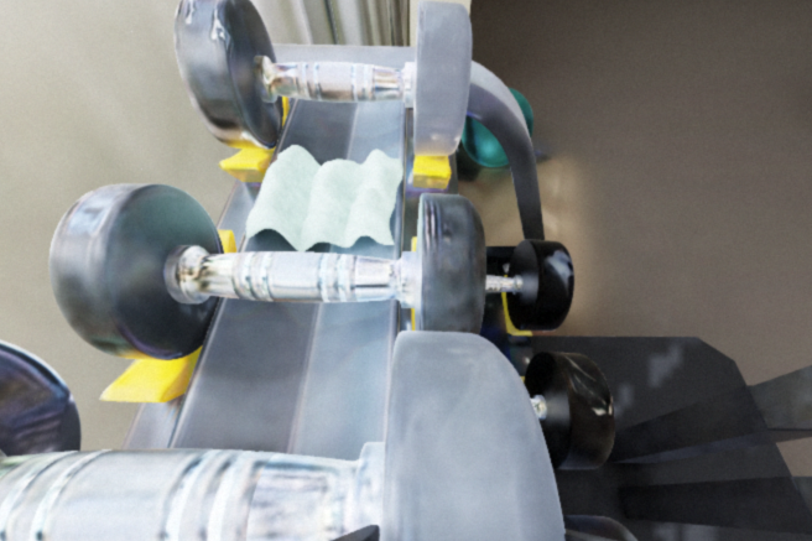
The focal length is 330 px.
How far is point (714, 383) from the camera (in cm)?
73.6
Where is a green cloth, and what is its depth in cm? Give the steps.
Pixel: (326, 207)
Endpoints: (258, 195), (394, 203)
Apparent size = √((394 - 258)² + (203 - 195)²) = 136 px
Actual size ≈ 11.1 cm
Distance from the camera = focal length · actual size / apparent size = 330 · 11.1 / 136 = 26.9 cm
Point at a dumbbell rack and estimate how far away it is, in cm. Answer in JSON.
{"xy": [521, 159], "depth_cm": 53.0}
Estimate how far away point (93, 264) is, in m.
0.16
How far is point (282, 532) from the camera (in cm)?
9.0
